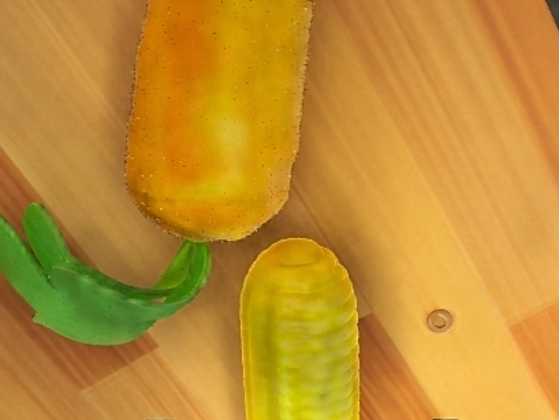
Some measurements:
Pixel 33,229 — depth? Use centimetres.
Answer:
13.9 cm
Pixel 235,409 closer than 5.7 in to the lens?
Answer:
No
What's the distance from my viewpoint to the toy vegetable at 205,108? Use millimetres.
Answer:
128 mm
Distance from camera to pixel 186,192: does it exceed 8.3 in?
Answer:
No
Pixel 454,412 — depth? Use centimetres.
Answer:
18.8 cm
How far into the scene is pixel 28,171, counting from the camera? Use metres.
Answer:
0.172 m
